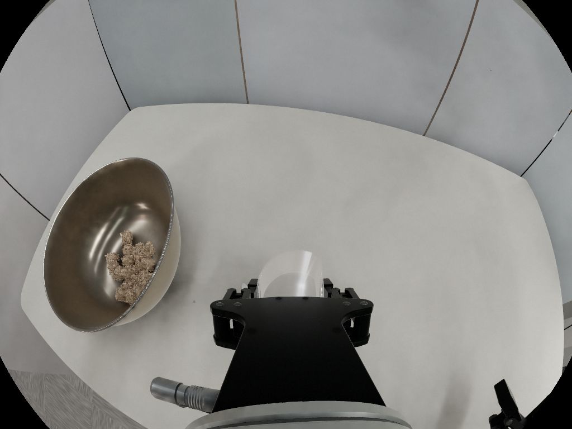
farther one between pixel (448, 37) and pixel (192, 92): Pixel (192, 92).
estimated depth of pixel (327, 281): 17.0 cm.
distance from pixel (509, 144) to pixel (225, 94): 71.1 cm.
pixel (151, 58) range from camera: 36.5 cm.
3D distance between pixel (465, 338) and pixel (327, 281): 24.2 cm.
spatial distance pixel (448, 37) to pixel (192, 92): 55.4 cm.
